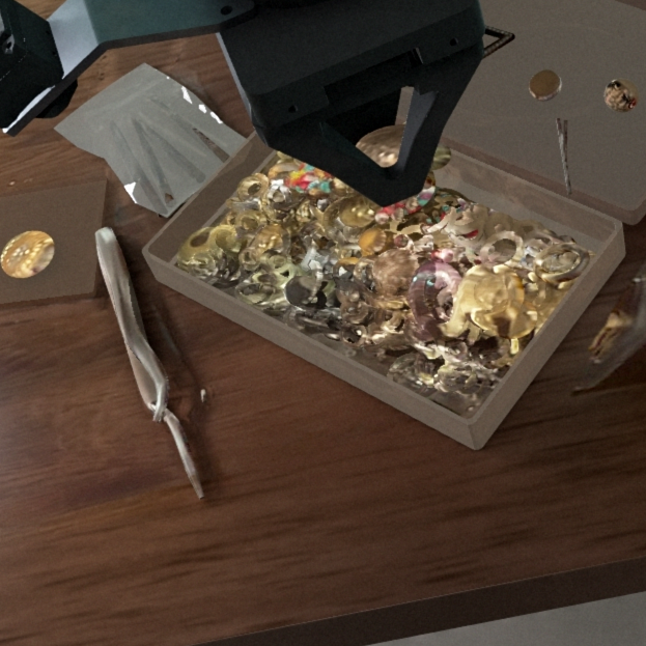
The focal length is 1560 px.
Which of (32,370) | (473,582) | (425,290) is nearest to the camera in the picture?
(473,582)

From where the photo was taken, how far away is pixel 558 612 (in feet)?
4.161

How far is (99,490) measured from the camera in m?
0.519

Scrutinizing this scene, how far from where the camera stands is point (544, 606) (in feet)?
1.586

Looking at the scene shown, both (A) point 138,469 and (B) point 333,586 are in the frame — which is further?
(A) point 138,469

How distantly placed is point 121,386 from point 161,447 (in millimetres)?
31

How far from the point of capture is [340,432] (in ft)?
1.675

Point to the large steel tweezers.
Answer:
(131, 325)

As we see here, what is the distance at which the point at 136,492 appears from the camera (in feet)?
1.692

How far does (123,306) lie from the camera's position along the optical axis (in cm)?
54.8

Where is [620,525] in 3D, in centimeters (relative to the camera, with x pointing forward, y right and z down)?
(47.0, 9.0, 6.1)

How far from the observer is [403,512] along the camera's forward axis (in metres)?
0.489

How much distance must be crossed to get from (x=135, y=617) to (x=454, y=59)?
20.1 cm

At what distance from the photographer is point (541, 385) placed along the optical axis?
1.651ft

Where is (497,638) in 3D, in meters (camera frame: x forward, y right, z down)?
(1.268, 0.142, 0.257)

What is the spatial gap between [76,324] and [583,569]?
206 mm

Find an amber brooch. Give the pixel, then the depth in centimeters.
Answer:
(21,256), 57.6 centimeters

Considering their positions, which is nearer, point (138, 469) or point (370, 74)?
point (370, 74)

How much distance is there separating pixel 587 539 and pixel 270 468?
0.349 feet
